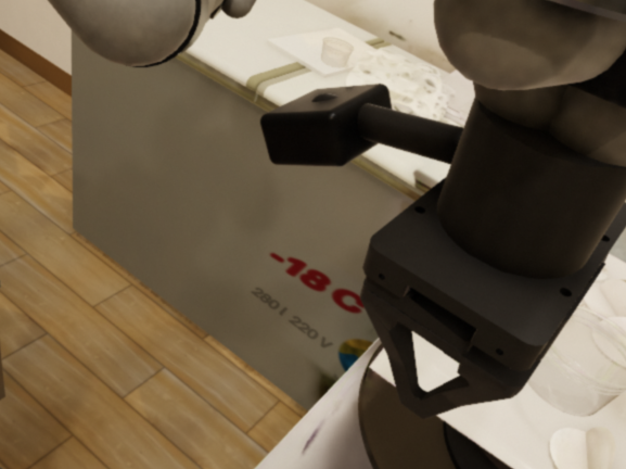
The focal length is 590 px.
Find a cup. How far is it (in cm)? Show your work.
Location: (337, 51)
Endpoints: (322, 48), (349, 57)
Apparent size = sqrt((349 - 322)^2 + (57 - 48)^2) = 28 px
Physical size ≈ 6.5 cm
Depth = focal length * physical size / apparent size = 590 * 6.5 / 28 = 137.0 cm
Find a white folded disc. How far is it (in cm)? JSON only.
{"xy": [590, 459], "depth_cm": 38.3}
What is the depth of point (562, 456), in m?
0.38
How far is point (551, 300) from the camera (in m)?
0.19
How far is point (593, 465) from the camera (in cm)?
37.6
